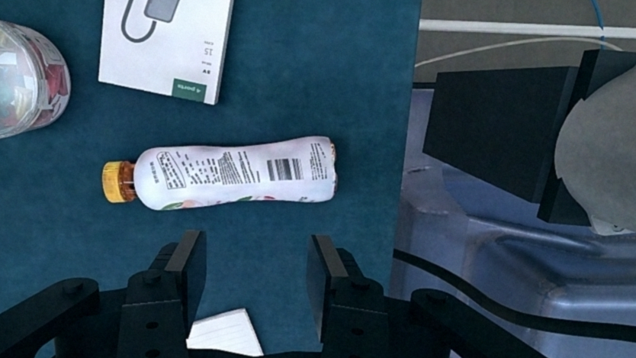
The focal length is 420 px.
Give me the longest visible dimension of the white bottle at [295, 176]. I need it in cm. 20.0 cm
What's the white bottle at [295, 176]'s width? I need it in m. 0.053 m
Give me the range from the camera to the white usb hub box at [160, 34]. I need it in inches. 15.0 in
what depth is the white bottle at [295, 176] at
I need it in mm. 379 mm
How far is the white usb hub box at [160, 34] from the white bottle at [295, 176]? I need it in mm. 177 mm
